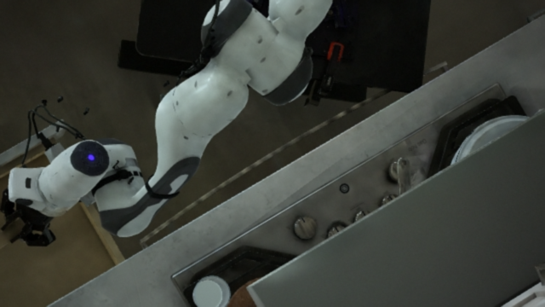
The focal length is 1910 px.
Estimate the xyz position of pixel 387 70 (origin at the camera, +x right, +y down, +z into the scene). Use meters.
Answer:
(0.238, -0.173, 3.961)

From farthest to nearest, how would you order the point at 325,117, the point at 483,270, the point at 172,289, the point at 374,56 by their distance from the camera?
1. the point at 325,117
2. the point at 374,56
3. the point at 172,289
4. the point at 483,270

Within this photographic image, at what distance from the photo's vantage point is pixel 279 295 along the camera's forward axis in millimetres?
2817

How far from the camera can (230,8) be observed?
3.311 m

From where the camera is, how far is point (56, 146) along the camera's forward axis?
3641 millimetres

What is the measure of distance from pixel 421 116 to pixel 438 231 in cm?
93.4

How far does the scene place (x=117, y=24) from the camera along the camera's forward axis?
463.4 cm

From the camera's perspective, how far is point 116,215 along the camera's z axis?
348.8 cm

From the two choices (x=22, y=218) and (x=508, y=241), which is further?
(x=22, y=218)

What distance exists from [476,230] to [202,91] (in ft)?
2.199

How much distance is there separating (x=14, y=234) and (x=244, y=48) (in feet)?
2.281

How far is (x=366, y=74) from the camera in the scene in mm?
3954

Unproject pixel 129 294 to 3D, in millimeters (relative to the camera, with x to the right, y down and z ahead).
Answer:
(-274, 269, 3633)

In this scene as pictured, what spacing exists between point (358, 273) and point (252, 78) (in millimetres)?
624

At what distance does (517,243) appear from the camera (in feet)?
9.300

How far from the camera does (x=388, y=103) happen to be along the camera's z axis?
15.501ft

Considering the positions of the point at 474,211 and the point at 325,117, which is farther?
the point at 325,117

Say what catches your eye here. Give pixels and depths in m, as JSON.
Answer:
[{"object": "long thin beige strip", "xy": [375, 96], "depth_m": 3.987}, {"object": "hob knob", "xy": [303, 226], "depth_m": 3.649}, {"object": "black stove grate", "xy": [262, 258], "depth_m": 3.631}]
